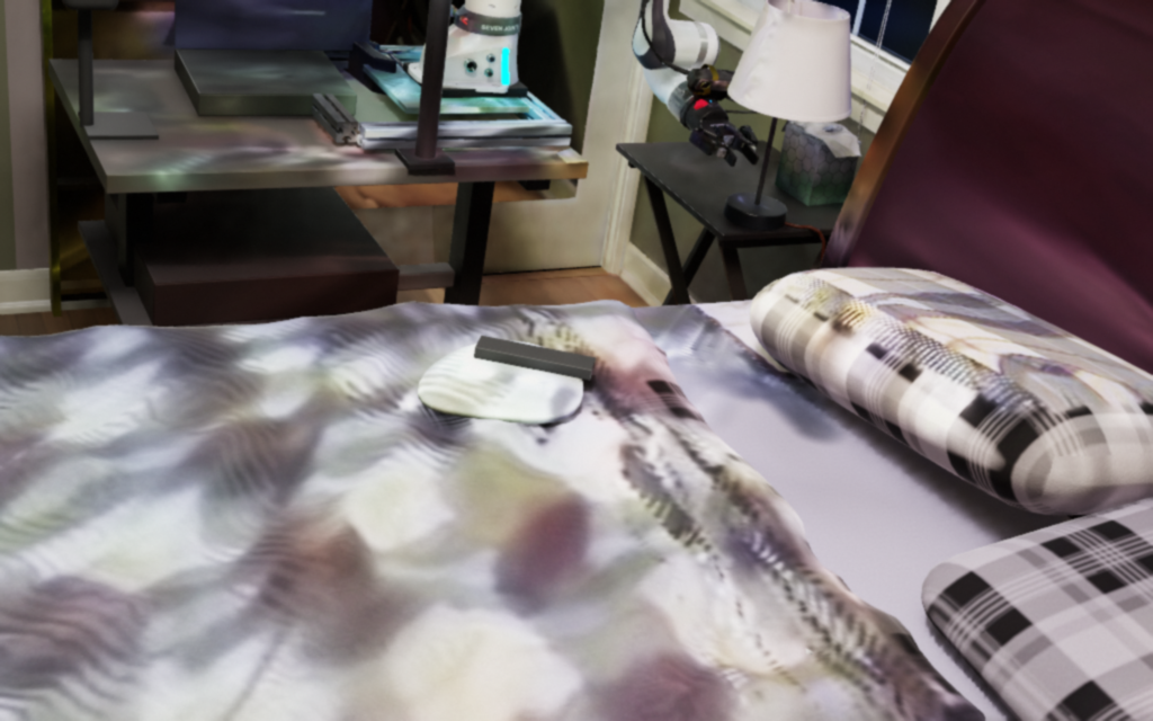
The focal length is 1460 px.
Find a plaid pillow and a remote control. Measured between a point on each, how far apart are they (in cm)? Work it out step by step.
Plaid pillow: at (1087, 441), depth ≈ 179.2 cm
Remote control: at (542, 359), depth ≈ 210.7 cm
Offset across the image ≈ 68.2 cm
Depth offset = 210.7 - 179.2 = 31.5 cm
Total distance = sqrt(offset across the image^2 + depth offset^2) = sqrt(68.2^2 + 31.5^2) = 75.1 cm
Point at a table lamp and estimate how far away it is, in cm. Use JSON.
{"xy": [811, 77], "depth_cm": 258.6}
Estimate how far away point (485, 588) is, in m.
1.71
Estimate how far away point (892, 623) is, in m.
1.74
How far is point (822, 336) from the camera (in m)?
2.12
